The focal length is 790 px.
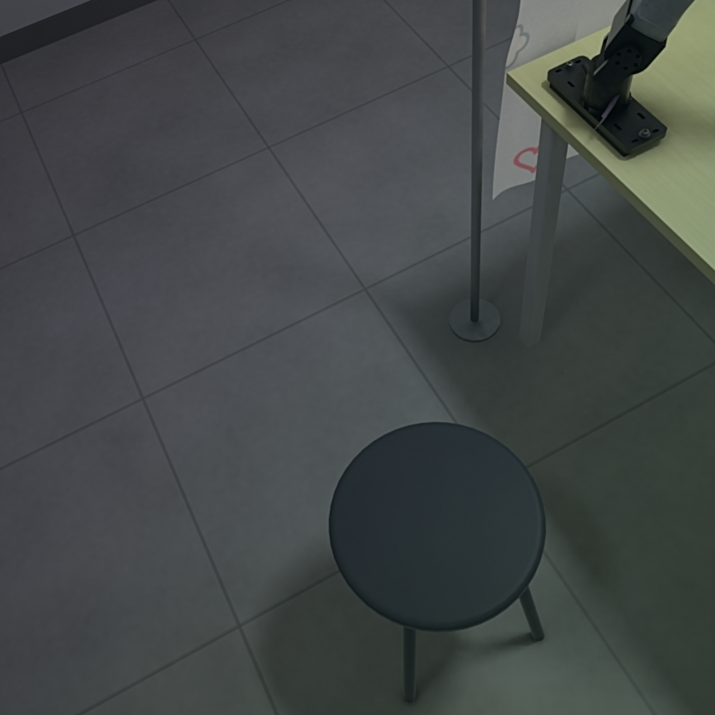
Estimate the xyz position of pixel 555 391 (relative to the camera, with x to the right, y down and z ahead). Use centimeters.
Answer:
(44.1, 7.6, 175.8)

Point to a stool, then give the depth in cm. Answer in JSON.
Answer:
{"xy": [437, 519], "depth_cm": 115.7}

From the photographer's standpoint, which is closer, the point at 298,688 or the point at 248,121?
the point at 298,688

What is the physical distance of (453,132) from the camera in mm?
2221

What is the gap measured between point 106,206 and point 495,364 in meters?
1.192

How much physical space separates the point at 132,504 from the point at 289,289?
0.647 metres

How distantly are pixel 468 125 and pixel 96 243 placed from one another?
3.556 feet

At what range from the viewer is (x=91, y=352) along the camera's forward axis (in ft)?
6.448

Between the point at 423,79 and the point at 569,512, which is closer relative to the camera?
the point at 569,512

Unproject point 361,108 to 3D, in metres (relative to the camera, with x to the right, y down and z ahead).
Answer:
(0.012, -0.732, 2.319)

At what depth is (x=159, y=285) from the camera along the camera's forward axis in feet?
6.740

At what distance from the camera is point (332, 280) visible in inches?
78.60

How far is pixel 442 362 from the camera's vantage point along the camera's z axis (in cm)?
183.1

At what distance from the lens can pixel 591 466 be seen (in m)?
1.657

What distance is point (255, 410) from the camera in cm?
182.2

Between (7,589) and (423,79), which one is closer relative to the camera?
(7,589)

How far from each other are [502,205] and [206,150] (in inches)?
34.49

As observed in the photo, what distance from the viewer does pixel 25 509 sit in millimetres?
1758
